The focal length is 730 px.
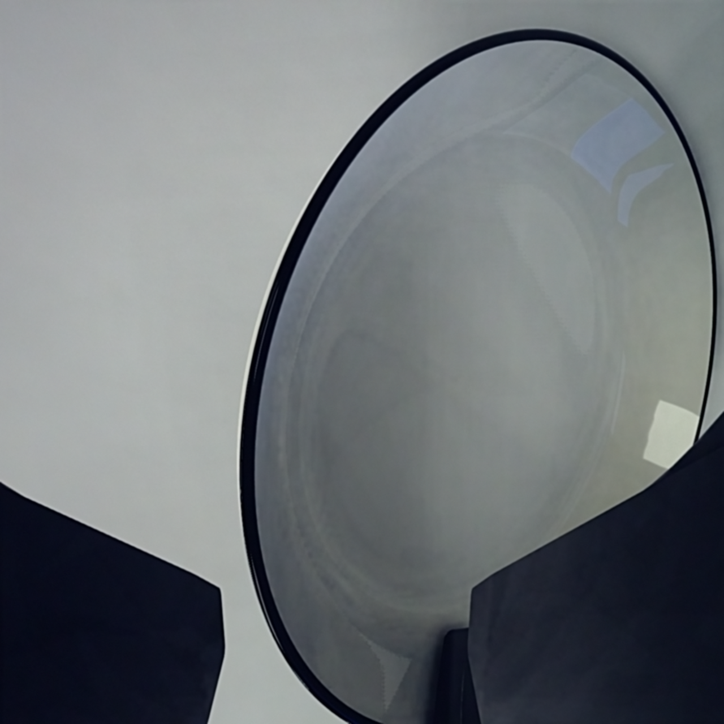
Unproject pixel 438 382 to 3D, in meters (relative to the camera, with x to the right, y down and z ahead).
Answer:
(0.021, 0.006, 0.199)

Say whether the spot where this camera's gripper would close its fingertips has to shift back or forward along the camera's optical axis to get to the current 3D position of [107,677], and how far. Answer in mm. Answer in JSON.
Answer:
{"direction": "back", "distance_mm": 45}

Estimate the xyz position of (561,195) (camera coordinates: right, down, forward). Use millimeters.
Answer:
(59, -49, 216)

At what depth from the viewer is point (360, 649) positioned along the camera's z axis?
0.18 metres

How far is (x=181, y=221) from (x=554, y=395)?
0.16 metres

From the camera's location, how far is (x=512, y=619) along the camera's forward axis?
80 mm

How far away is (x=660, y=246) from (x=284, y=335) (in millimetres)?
140

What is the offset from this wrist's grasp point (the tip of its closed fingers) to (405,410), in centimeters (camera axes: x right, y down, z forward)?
(1.4, -2.5, 8.4)

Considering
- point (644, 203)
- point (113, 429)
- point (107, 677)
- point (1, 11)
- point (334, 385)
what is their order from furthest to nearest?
point (113, 429)
point (1, 11)
point (644, 203)
point (334, 385)
point (107, 677)

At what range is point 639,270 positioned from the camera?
239mm

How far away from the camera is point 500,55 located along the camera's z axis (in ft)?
0.53

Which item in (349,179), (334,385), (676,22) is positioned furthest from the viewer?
(676,22)

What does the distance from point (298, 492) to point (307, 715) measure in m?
0.44

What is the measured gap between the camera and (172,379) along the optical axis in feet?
1.16

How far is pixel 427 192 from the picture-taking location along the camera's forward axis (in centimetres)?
18.3

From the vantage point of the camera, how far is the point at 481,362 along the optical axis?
0.684ft

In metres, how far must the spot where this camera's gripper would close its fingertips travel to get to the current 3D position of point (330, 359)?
0.08

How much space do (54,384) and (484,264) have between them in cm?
26.9

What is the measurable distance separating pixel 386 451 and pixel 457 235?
0.196ft

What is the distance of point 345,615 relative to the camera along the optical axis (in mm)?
184

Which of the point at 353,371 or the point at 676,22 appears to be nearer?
the point at 353,371

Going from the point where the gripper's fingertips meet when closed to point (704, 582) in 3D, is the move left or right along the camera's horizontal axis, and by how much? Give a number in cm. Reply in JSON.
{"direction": "right", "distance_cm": 2.1}

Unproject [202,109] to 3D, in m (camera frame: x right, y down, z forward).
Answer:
(-0.056, -0.089, 0.258)

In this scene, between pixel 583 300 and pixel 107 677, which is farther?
pixel 583 300

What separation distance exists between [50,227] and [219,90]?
11.2cm

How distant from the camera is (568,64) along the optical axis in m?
0.18

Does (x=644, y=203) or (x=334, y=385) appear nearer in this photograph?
(x=334, y=385)
